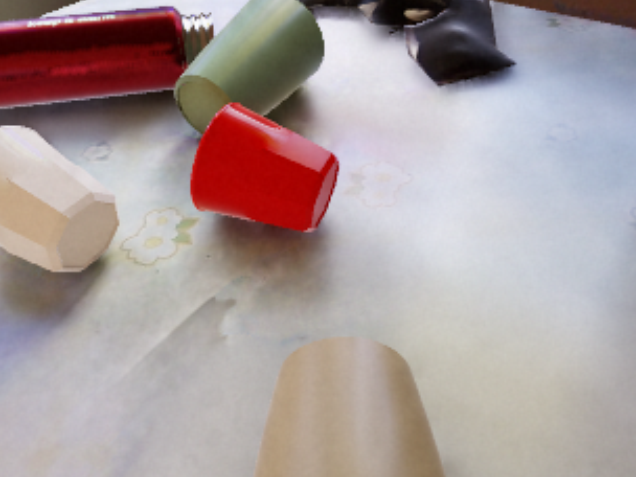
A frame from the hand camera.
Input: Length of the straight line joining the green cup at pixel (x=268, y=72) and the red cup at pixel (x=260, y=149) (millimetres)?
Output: 105
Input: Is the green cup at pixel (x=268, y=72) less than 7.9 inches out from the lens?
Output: no
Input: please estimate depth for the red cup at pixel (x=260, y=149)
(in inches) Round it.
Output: 11
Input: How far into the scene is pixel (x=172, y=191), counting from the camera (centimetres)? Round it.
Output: 35
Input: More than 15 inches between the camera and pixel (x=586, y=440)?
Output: no
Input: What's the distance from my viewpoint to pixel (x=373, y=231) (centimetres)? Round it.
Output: 32
